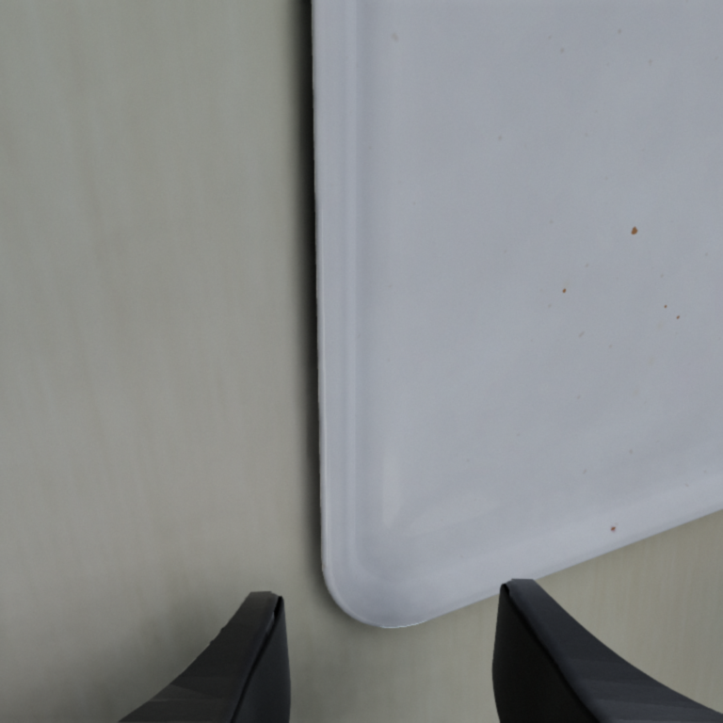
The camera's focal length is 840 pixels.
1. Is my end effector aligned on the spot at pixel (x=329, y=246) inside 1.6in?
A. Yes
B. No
B
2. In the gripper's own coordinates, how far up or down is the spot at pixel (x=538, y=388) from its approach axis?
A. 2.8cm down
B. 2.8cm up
B
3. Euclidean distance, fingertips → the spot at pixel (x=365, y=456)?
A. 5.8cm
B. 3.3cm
A
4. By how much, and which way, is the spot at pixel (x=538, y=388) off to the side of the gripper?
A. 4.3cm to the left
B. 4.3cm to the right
B
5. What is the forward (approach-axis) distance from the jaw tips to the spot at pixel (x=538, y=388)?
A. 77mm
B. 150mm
A
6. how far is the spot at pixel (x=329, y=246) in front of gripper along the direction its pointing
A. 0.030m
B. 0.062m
A
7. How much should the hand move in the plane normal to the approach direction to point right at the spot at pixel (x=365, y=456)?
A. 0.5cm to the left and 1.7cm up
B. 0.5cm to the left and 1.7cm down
A
